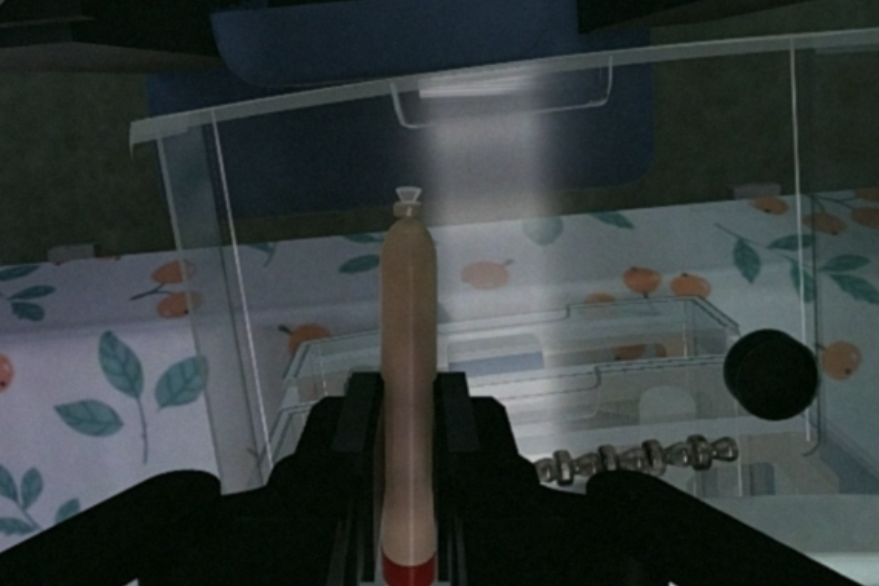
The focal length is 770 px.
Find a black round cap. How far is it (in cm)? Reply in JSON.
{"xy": [768, 367], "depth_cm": 26.3}
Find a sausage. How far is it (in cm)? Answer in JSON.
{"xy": [410, 273], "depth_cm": 14.0}
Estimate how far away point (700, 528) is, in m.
0.10
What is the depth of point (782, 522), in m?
0.21
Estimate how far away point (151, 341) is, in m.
0.41
